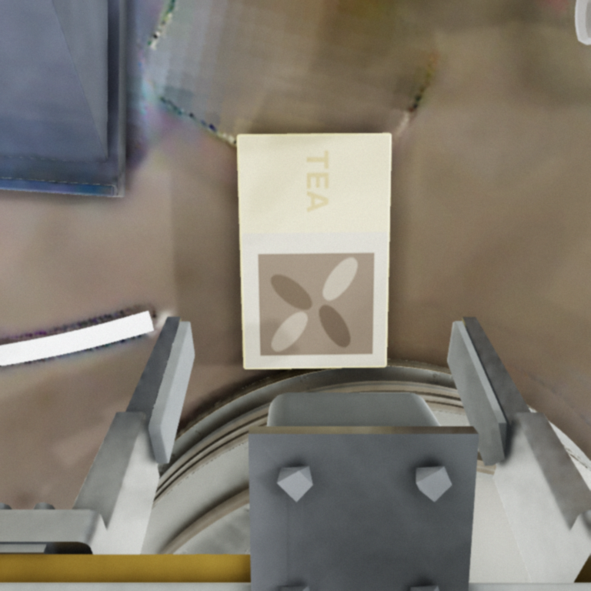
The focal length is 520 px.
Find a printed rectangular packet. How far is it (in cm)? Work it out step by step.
Position in the image: (288, 320)
Edges: (314, 133), (316, 368)
Apparent size = sqrt((316 - 314)**2 + (368 - 133)**2) = 235 px
Physical size ~ 8.9 cm
Distance from the camera = focal length * physical size / apparent size = 520 * 8.9 / 235 = 19.7 cm
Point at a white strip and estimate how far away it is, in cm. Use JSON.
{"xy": [7, 353], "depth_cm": 22.4}
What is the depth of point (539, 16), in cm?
20.5
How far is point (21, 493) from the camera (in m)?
0.237
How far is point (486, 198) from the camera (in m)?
0.218
